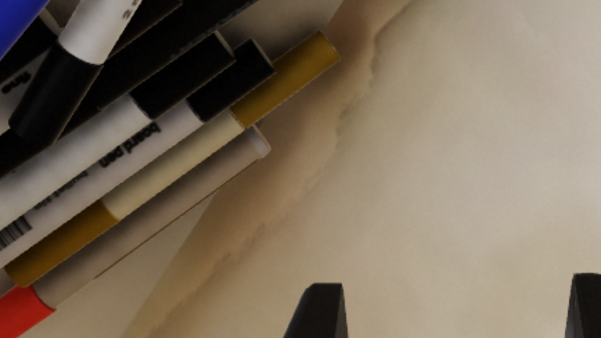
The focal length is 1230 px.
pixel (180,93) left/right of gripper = left
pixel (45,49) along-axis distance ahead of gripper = 19 cm
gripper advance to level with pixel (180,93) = 21 cm
